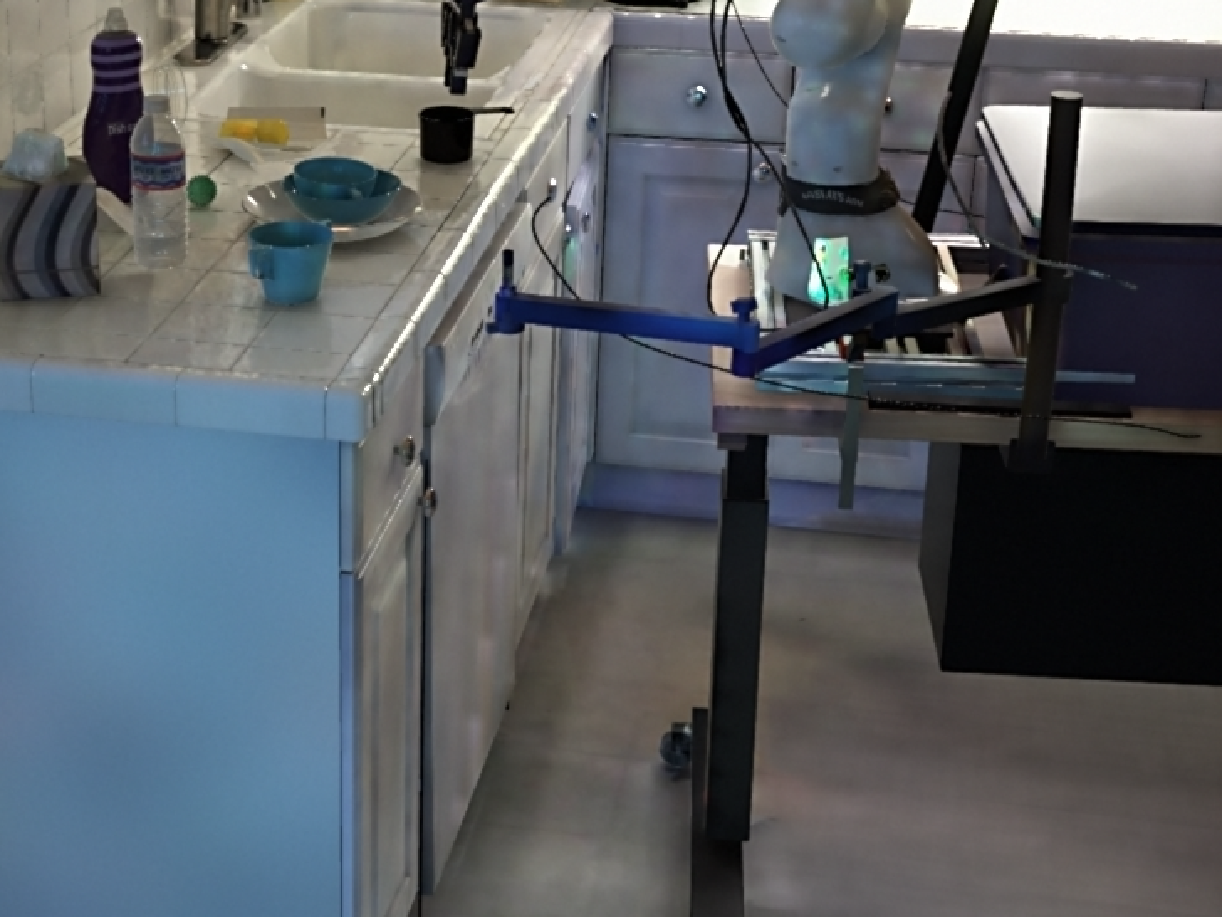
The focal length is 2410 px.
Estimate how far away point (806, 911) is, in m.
3.181
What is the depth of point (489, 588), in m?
3.259
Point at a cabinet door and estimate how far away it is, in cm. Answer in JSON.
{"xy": [395, 765], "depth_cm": 278.5}
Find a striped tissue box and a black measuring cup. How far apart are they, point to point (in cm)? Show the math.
Striped tissue box: at (42, 190), depth: about 262.3 cm
Black measuring cup: at (437, 131), depth: about 313.9 cm
Gap across the image: about 46.2 cm
Depth gap = 313.9 - 262.3 = 51.6 cm
Total distance = sqrt(gap across the image^2 + depth gap^2) = sqrt(46.2^2 + 51.6^2) = 69.3 cm
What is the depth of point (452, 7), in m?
3.076
